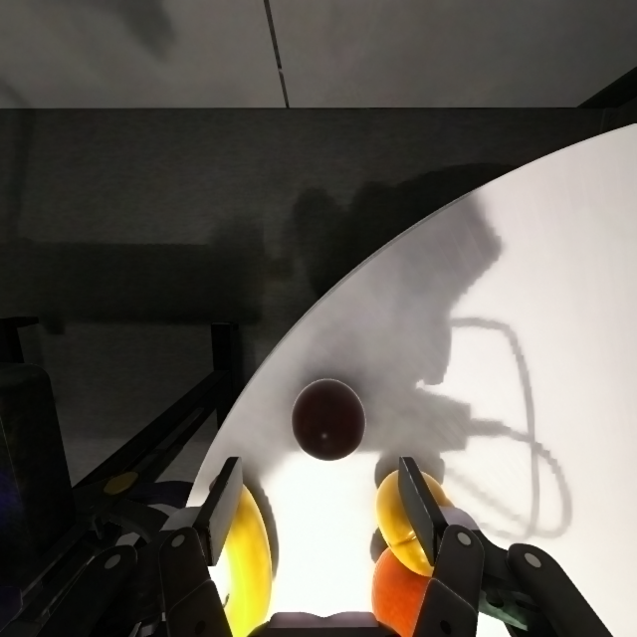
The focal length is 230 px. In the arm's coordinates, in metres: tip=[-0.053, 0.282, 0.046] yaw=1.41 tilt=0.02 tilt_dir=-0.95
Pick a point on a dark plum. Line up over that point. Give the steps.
Dark plum: pixel (333, 408)
Going straight down, the gripper lands at: (320, 450)
Offset right in the image: about 0.008 m
Offset up in the image: about 0.024 m
Image right, in the arm's axes = (cos(yaw), sin(yaw)) = (cos(1.41), sin(1.41)) = (0.160, 0.987)
Image up, in the arm's axes = (-sin(yaw), cos(yaw)) = (-0.987, 0.160)
Move = offset right * image right + offset up * image up = 0.008 * (0.160, 0.987) + 0.024 * (-0.987, 0.160) = (-0.022, 0.012) m
Target = tip + move = (-0.053, 0.282) + (-0.022, 0.012) = (-0.075, 0.294) m
Distance to move = sqrt((-0.022)^2 + 0.012^2) = 0.025 m
Lined up before moving (within 0.02 m)? 0.025 >= 0.02, so no
